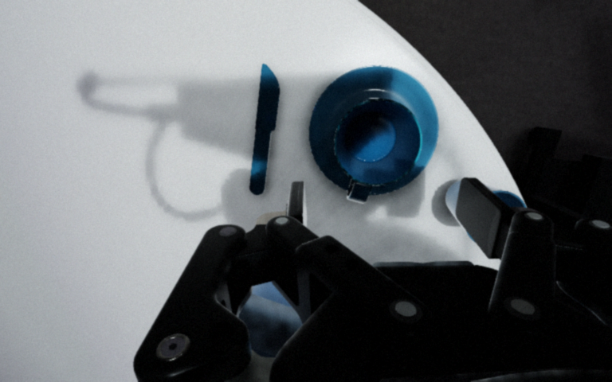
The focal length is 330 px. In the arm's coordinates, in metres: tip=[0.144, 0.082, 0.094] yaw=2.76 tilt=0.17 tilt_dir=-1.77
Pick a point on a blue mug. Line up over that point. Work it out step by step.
Blue mug: at (389, 127)
Spot straight below the gripper: (359, 158)
Gap right in the image ≈ 0.022 m
Gap up in the image ≈ 0.024 m
Image right, in the arm's axes = (cos(yaw), sin(yaw)) = (cos(2.76), sin(2.76)) = (-0.928, 0.372)
Image up, in the arm's axes = (-sin(yaw), cos(yaw)) = (-0.372, -0.928)
Move = gap right · image right + gap up · image up = 0.022 · (-0.928, 0.372) + 0.024 · (-0.372, -0.928) = (-0.029, -0.014) m
Target = tip + move = (0.144, 0.082) + (-0.029, -0.014) = (0.115, 0.068) m
Distance to move = √((-0.029)² + (-0.014)²) = 0.032 m
Lined up before moving (within 0.02 m)? 0.032 ≥ 0.02, so no
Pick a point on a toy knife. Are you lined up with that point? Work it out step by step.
Toy knife: at (266, 111)
Spot straight below the gripper: (359, 158)
Gap right in the image ≈ -0.073 m
Gap up in the image ≈ 0.037 m
Image right, in the arm's axes = (cos(yaw), sin(yaw)) = (cos(2.76), sin(2.76)) = (-0.928, 0.372)
Image up, in the arm's axes = (-sin(yaw), cos(yaw)) = (-0.372, -0.928)
Move = gap right · image right + gap up · image up = -0.073 · (-0.928, 0.372) + 0.037 · (-0.372, -0.928) = (0.054, -0.061) m
Target = tip + move = (0.144, 0.082) + (0.054, -0.061) = (0.198, 0.021) m
Distance to move = √(0.054² + (-0.061)²) = 0.081 m
Lined up (within 0.02 m)? 0.081 ≥ 0.02, so no
